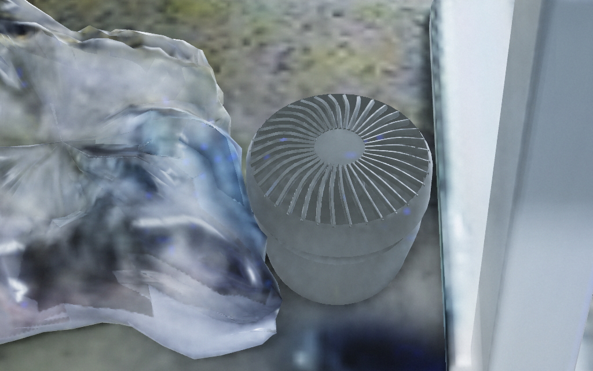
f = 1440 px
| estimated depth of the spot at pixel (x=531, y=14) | 57.0 centimetres |
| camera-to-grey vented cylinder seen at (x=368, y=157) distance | 86.3 centimetres |
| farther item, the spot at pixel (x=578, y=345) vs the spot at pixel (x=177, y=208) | The spot at pixel (x=177, y=208) |
